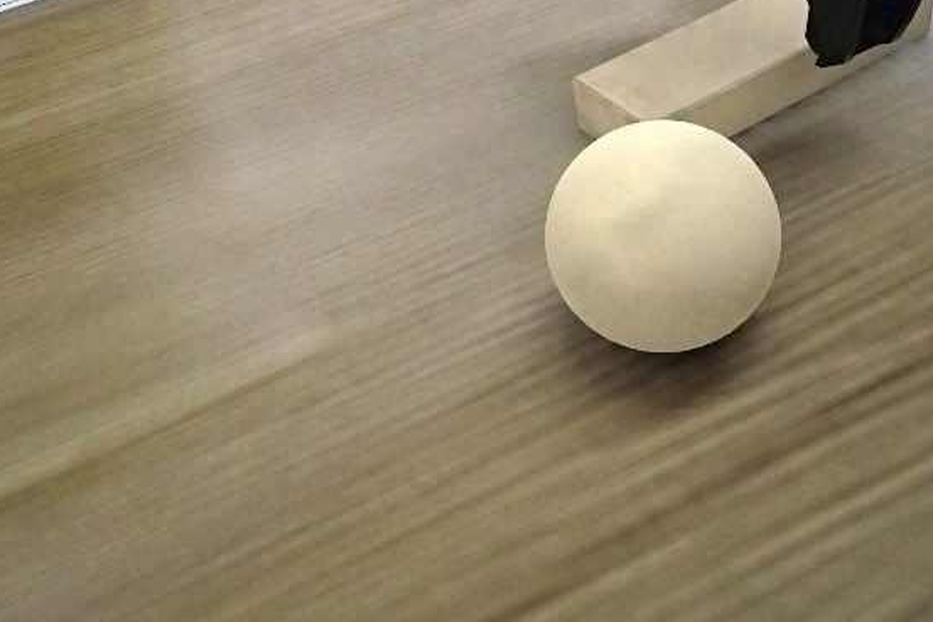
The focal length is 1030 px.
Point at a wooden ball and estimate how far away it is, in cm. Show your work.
Position in the image: (633, 199)
Opposite edges: (544, 235), (780, 235)
Size in pixels = 780 - 544 = 236 px
True size ~ 4.0 cm
Depth = focal length * true size / size in pixels = 1030 * 4.0 / 236 = 17.5 cm
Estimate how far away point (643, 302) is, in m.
0.168
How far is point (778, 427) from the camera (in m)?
0.174
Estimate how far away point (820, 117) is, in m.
0.242
